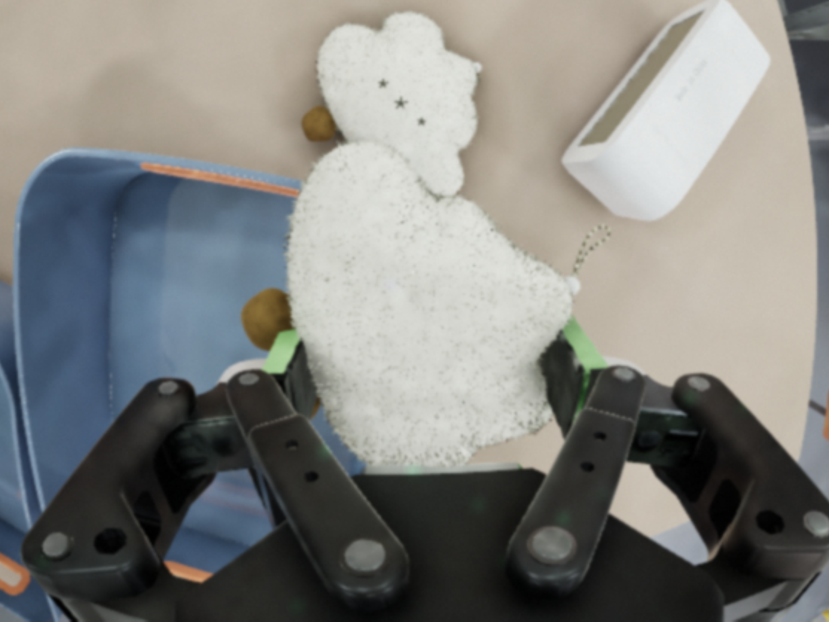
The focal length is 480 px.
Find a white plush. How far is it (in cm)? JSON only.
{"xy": [456, 314], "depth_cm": 11.4}
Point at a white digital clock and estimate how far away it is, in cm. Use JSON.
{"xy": [698, 98], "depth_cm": 19.8}
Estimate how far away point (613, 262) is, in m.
0.283
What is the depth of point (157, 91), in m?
0.254
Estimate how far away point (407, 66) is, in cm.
22.0
